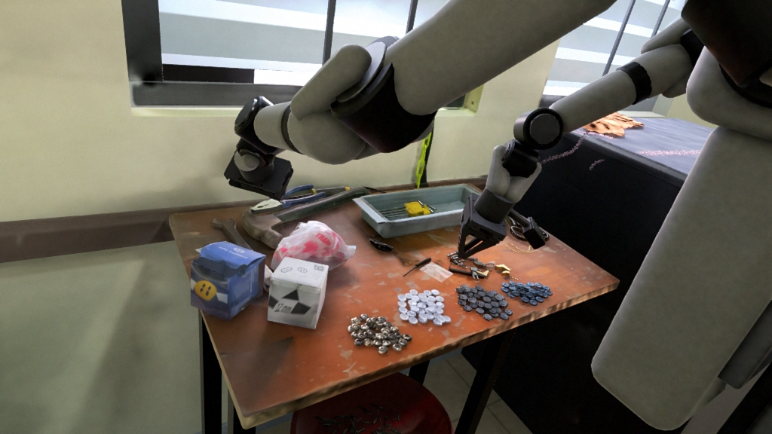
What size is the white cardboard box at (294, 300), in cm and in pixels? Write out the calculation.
Actual span ≈ 9.5 cm
Endpoints: (290, 324), (303, 260)
Span in pixels = √((303 − 290)² + (324 − 260)²) = 65 px
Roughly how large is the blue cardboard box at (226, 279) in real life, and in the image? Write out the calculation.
Actual span ≈ 11.1 cm
Endpoints: (223, 319), (229, 242)
Span in pixels = √((229 − 223)² + (319 − 242)²) = 77 px
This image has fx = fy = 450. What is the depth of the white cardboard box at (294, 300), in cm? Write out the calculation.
Distance from the camera = focal length × actual span / span in pixels = 450 × 9.5 / 65 = 65.8 cm
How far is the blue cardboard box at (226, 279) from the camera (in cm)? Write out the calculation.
Distance from the camera = focal length × actual span / span in pixels = 450 × 11.1 / 77 = 64.9 cm
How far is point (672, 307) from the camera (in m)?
0.39
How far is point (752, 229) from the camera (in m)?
0.34
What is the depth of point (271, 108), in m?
0.55
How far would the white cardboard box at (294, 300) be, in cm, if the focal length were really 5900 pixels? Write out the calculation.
Distance from the camera = focal length × actual span / span in pixels = 5900 × 9.5 / 65 = 862.3 cm
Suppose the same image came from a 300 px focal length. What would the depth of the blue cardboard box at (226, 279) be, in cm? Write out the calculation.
Distance from the camera = focal length × actual span / span in pixels = 300 × 11.1 / 77 = 43.2 cm
